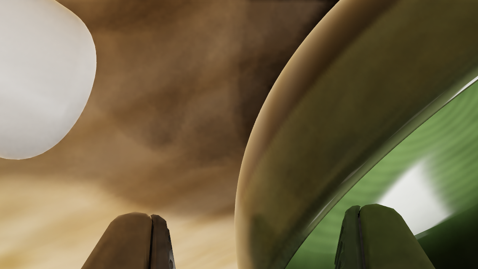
| the spot at <441, 129> left/right of gripper | right |
| sideways alignment to the spot at <407, 215> | right by 8 centimetres |
| forward fingertip travel left to the spot at <407, 215> | 5 centimetres |
| gripper advance needed to reach the spot at <441, 129> | 5 centimetres |
